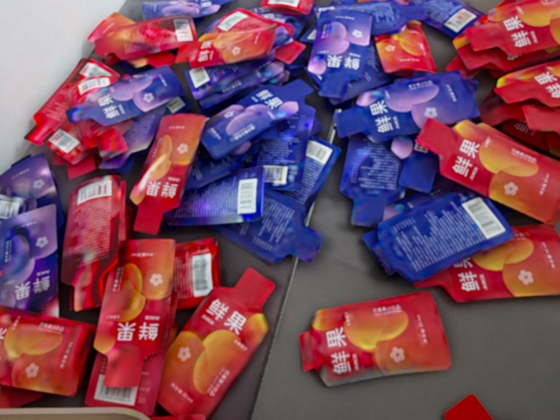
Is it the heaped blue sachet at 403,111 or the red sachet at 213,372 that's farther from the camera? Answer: heaped blue sachet
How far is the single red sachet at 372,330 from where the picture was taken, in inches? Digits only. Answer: 15.3
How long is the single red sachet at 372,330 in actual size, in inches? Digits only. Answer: 5.0
